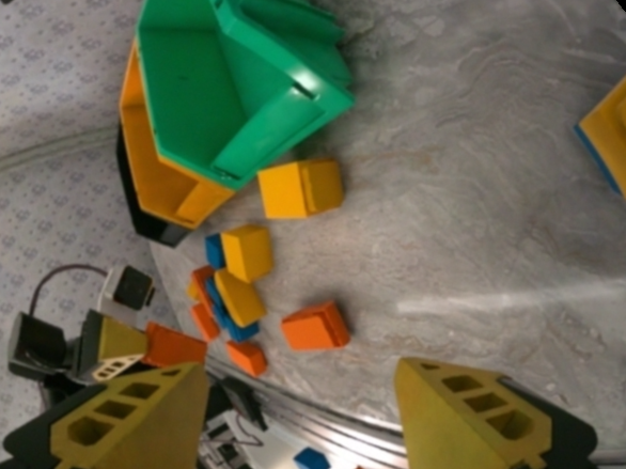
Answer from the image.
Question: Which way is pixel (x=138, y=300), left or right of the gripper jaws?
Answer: left

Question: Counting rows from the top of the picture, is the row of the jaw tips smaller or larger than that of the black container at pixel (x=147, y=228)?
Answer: larger

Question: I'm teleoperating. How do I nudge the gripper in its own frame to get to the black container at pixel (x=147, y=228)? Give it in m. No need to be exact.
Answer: 0.22 meters left, 0.03 meters down and 0.28 meters forward

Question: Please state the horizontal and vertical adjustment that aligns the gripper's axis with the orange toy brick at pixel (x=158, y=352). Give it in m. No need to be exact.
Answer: 0.11 meters left and 0.06 meters down

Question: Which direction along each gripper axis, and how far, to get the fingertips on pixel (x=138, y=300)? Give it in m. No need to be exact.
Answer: 0.17 meters left, 0.07 meters down and 0.15 meters forward

